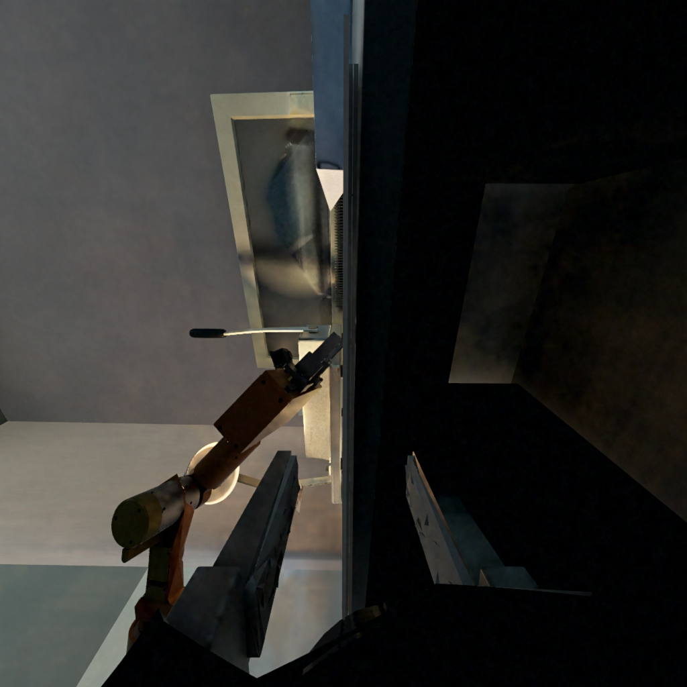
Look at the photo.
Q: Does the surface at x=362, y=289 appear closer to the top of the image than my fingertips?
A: Yes
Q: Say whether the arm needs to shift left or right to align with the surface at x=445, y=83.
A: Right
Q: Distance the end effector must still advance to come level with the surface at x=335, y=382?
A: Approx. 36.9cm
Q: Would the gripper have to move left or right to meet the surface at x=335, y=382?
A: Left
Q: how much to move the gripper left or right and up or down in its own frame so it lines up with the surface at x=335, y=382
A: Left by 1.8cm / down by 9.3cm
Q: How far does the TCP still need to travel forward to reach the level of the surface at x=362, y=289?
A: Approx. 5.3cm
